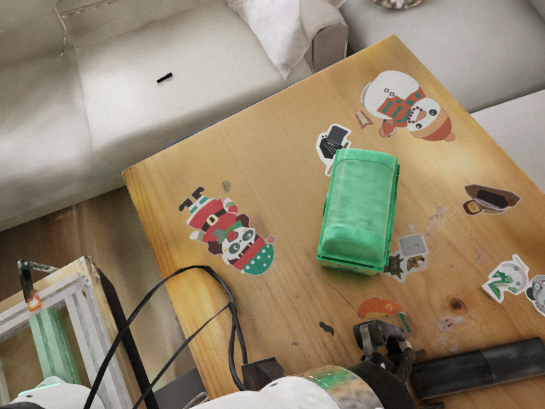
Width across the green treasure chest at (369, 226), please.

Around 8.4 centimetres across.

how long is the thing, the green treasure chest at (369, 226)

It's about 14.3 centimetres long.

Give me the depth of the green treasure chest at (369, 226).

It's 38.6 centimetres away.

